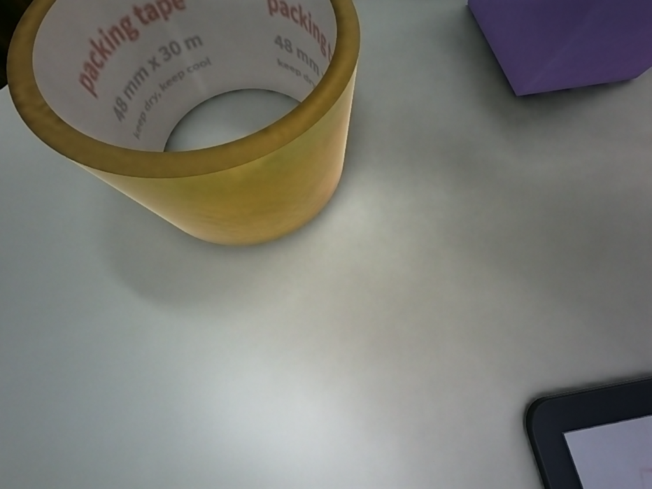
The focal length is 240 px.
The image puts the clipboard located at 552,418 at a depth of three inches.
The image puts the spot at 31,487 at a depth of three inches.
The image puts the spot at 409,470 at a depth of three inches.
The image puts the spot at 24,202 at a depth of four inches.
